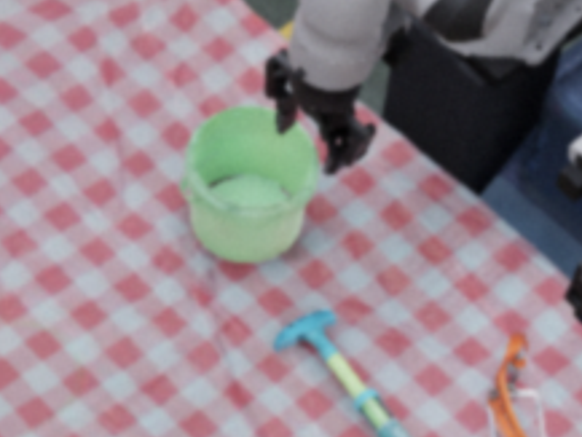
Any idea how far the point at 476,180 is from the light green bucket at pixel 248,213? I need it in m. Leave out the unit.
0.54

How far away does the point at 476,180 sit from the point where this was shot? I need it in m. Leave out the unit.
3.62

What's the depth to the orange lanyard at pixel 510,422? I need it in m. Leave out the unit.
3.16

